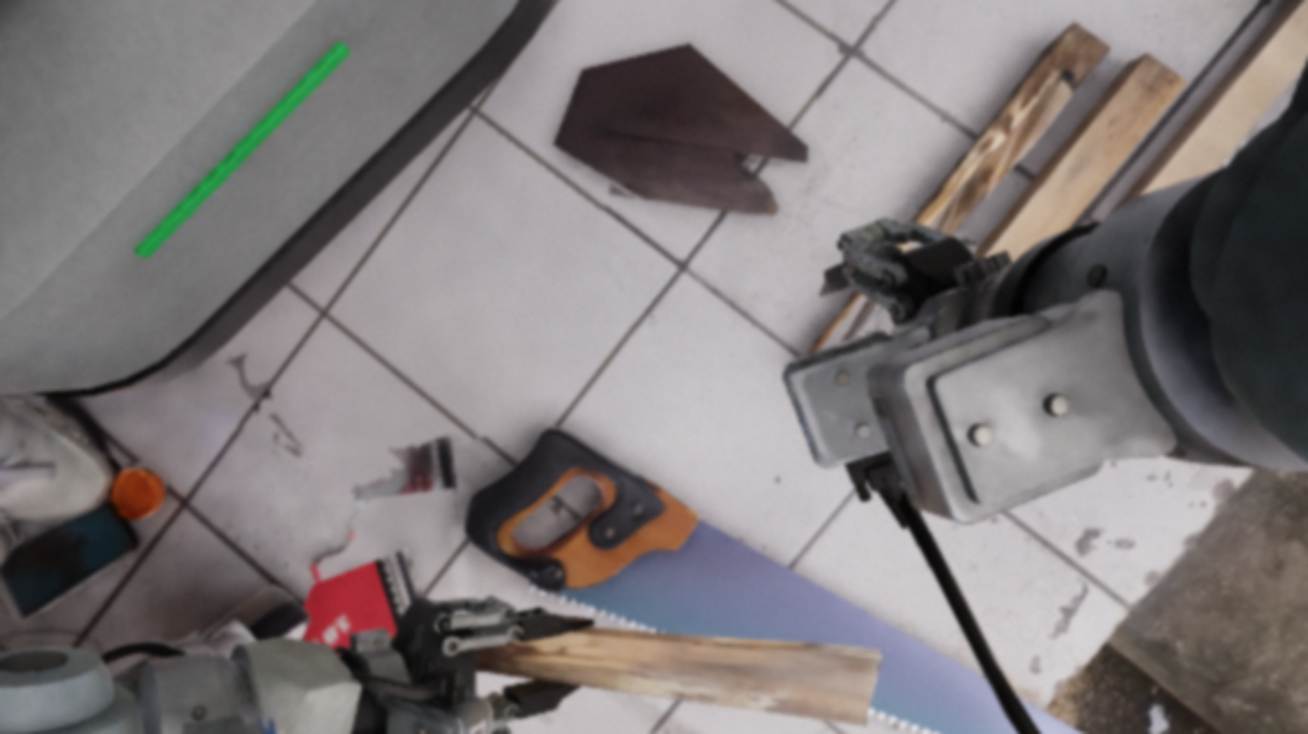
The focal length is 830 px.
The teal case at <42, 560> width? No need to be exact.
5cm
